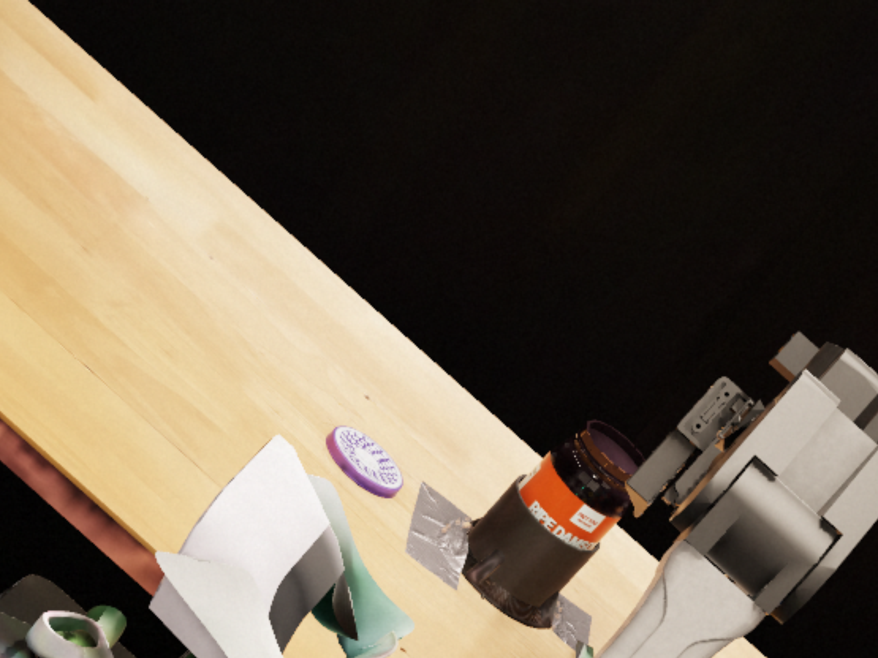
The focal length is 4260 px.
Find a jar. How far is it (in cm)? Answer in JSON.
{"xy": [567, 503], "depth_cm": 307.3}
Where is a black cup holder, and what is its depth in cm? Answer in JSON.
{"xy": [497, 560], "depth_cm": 309.1}
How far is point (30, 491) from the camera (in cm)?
376.1
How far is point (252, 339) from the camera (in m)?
3.16
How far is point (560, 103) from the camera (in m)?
3.54
